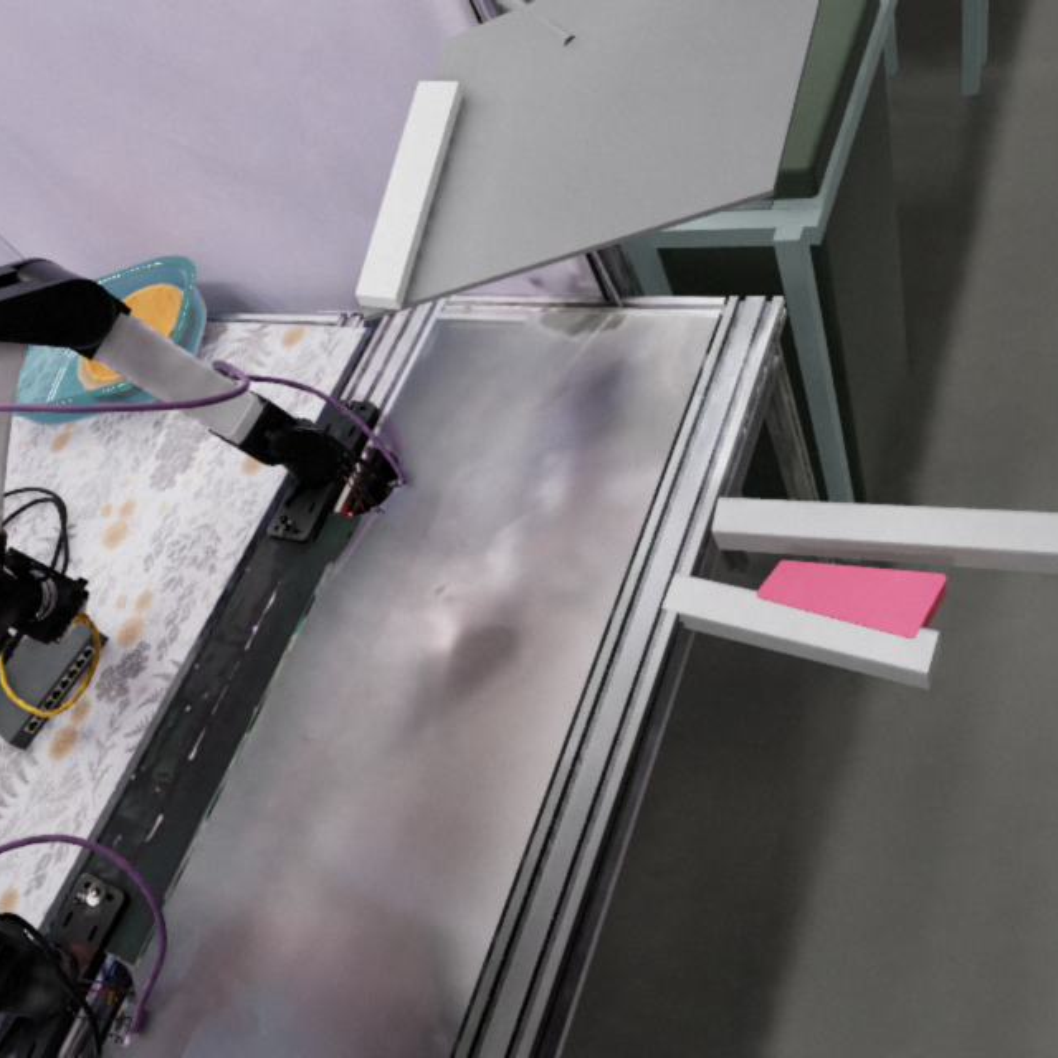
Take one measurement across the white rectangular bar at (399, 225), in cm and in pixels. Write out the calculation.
Physical size ~ 18.7 cm
Edges: (376, 307), (441, 81)
Size in pixels = sqrt((441 - 376)**2 + (307 - 81)**2) = 235 px
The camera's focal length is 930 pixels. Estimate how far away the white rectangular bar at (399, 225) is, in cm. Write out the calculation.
Distance = focal length * physical size / size in pixels = 930 * 18.7 / 235 = 74.0 cm
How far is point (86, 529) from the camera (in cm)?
127.8
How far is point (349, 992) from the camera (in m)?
0.804
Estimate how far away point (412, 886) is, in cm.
83.0
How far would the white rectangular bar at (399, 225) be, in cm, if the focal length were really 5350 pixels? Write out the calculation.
Distance = focal length * physical size / size in pixels = 5350 * 18.7 / 235 = 425.7 cm
